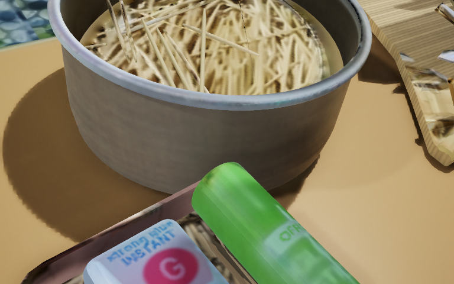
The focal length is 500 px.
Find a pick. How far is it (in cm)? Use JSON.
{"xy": [206, 1], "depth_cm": 21.9}
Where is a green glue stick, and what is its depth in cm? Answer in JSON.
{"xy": [272, 245], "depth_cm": 12.6}
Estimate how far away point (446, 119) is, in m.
0.221
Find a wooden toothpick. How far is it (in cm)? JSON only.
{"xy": [153, 46], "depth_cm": 19.7}
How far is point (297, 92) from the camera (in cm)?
14.8
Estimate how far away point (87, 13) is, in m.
0.205
